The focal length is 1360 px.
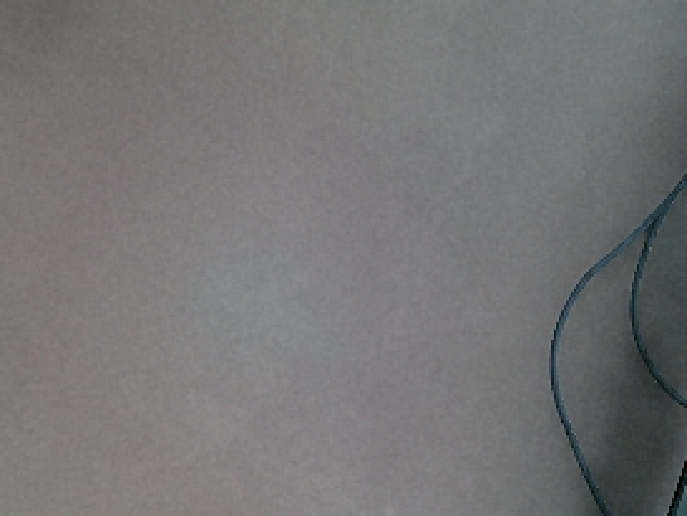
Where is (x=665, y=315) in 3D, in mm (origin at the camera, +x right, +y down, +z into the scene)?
(242, 44, 1047)

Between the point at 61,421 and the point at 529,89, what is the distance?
0.48m

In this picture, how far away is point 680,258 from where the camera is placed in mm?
1077

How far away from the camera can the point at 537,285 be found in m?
1.03

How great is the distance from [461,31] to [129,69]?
28.3cm

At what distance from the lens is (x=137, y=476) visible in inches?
34.81

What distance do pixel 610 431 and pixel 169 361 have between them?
12.55 inches

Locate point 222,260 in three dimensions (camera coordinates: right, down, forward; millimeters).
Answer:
(-88, 2, 981)

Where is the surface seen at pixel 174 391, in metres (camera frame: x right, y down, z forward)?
(-0.115, 0.091, 0.921)

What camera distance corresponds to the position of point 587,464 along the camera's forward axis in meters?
0.97

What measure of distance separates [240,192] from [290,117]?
0.08 meters

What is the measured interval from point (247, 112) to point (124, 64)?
0.10 m

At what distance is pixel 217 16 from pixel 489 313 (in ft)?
1.06

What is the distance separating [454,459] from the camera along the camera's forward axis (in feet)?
3.10

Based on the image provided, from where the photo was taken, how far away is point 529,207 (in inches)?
42.05

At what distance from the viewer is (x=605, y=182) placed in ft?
3.60

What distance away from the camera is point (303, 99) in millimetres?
1070

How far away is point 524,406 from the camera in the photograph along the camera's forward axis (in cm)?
97.9
